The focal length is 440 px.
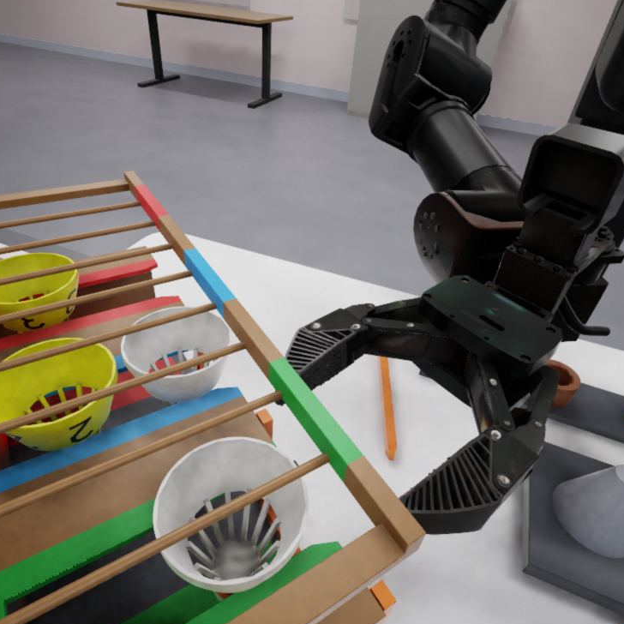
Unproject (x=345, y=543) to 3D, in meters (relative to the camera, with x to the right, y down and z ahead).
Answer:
(0.024, 0.165, 0.314)

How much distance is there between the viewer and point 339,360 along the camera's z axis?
10.80 inches

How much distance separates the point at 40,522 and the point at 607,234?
380 millimetres

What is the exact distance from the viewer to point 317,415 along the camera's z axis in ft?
0.58

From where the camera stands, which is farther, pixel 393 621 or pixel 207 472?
pixel 393 621

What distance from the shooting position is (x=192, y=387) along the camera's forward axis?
25.6 cm

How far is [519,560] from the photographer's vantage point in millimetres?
316

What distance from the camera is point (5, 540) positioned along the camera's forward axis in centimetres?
19.7

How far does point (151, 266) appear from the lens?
0.38 m

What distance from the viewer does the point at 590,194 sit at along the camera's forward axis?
0.821 feet

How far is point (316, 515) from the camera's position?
0.33 metres

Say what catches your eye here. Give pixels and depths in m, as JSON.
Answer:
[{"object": "white shuttlecock", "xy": [243, 558], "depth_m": 0.227}]

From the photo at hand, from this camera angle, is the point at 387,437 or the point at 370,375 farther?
the point at 370,375

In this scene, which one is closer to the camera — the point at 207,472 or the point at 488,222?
the point at 207,472

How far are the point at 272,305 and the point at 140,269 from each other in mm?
184

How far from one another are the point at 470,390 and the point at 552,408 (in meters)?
0.20

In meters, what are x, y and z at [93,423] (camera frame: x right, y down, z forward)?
(-0.119, 0.061, 0.236)

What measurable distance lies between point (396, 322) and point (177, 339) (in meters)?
0.15
